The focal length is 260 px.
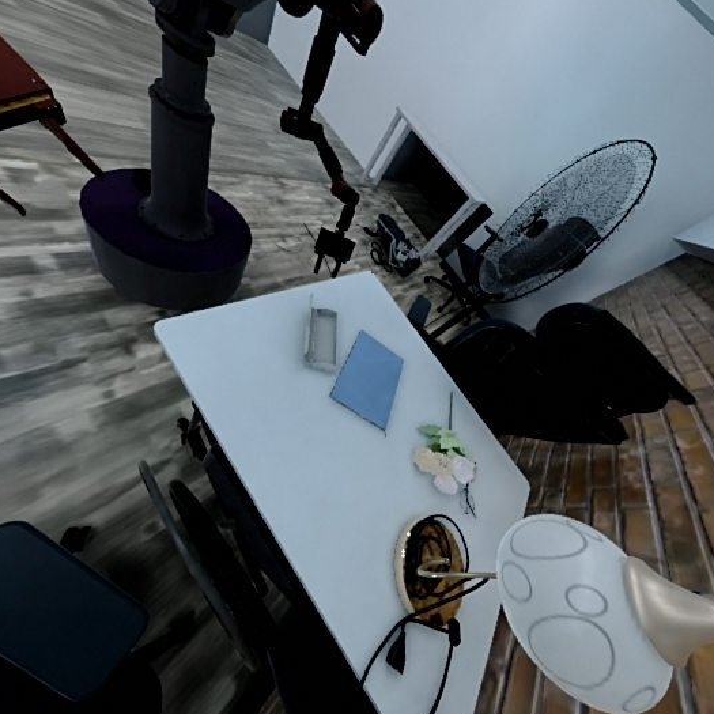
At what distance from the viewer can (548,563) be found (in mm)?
257

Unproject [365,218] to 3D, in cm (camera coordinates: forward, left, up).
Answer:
(247.0, -9.9, 138.9)

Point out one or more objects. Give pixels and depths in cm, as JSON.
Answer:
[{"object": "blue notebook", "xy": [362, 376], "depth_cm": 61.1}, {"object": "table lamp", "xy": [635, 619], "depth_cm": 22.2}, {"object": "glasses case", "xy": [321, 358], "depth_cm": 58.4}, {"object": "white desk", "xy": [426, 249], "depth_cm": 258.6}]

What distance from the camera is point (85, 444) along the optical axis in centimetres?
88.9

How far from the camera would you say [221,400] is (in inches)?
17.64

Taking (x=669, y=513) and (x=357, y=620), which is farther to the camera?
(x=669, y=513)

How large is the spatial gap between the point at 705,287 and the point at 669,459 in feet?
4.009

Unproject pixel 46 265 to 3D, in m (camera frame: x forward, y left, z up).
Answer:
(1.029, 1.190, 0.368)

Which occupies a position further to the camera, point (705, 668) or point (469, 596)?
point (469, 596)

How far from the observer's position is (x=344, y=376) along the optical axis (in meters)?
0.585

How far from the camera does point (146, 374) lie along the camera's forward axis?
3.438ft

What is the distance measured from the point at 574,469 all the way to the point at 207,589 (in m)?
0.930

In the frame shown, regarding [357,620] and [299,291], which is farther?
[299,291]

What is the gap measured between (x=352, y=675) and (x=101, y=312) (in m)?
1.358

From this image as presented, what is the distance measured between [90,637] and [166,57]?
1.149 metres

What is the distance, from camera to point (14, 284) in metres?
0.958

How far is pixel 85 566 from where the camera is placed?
37.6 cm

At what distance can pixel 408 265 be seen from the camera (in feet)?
7.093
